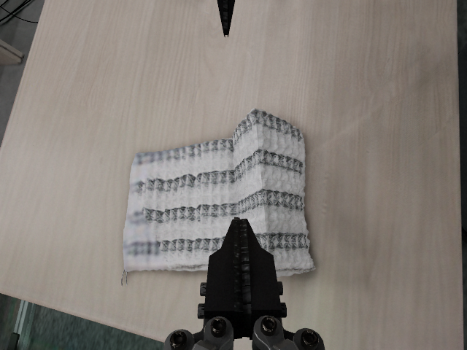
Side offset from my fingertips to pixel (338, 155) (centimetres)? Right: 10 centimetres
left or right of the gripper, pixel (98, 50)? Left
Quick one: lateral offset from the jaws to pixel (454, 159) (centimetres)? Right: 19 centimetres
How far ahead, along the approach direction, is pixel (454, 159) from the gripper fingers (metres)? 0.10 metres
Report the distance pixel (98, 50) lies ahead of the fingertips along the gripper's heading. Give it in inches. 13 inches
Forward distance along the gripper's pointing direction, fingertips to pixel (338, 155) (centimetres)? 13 centimetres
